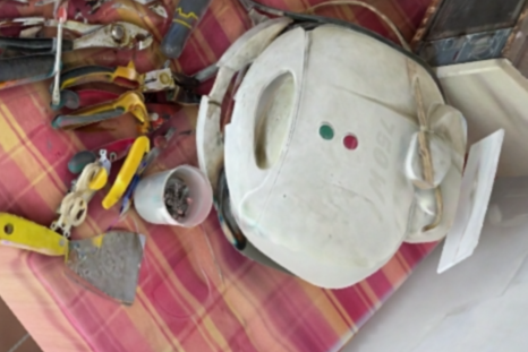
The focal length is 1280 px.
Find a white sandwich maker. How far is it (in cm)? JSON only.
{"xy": [290, 160], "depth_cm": 141.8}
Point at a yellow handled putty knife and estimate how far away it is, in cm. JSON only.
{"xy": [116, 277], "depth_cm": 144.2}
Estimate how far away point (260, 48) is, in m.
1.49
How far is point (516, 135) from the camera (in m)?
1.56
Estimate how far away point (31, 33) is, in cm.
139.1
